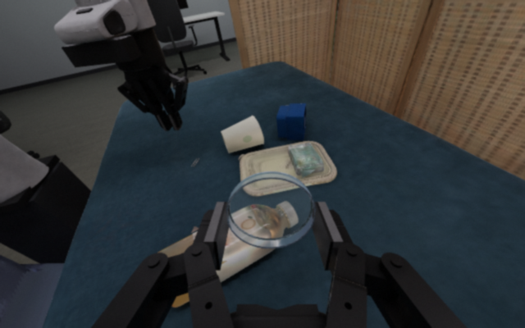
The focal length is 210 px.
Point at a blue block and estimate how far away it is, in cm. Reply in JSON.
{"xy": [286, 126], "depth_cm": 45.9}
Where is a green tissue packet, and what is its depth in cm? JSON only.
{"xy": [300, 157], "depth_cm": 39.4}
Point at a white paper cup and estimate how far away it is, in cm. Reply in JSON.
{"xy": [233, 134], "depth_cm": 44.1}
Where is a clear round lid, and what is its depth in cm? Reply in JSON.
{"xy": [259, 209], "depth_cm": 14.6}
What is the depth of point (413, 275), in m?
0.089
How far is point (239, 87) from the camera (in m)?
0.780
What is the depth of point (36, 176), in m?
0.471
